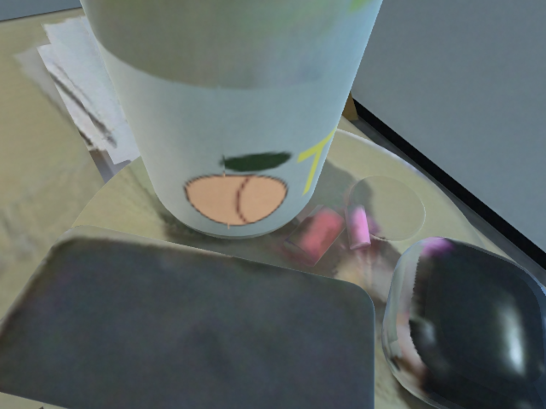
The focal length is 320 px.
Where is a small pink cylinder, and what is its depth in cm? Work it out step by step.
Pixel: (353, 230)
Edges: (354, 204), (360, 250)
Size in pixels = √((360 - 354)² + (250 - 204)²) = 46 px
Physical size ≈ 2.0 cm
Depth = focal length × physical size / size in pixels = 320 × 2.0 / 46 = 13.9 cm
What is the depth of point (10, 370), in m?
0.081
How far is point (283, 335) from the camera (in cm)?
9.2
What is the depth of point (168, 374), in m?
0.083
